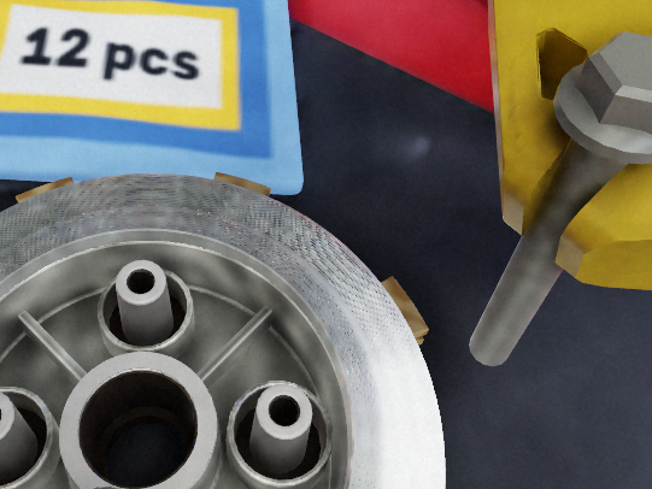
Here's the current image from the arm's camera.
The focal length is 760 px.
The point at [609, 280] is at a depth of 9 centimetres.
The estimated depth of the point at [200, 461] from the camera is 14 centimetres.
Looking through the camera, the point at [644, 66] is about 7 centimetres away.
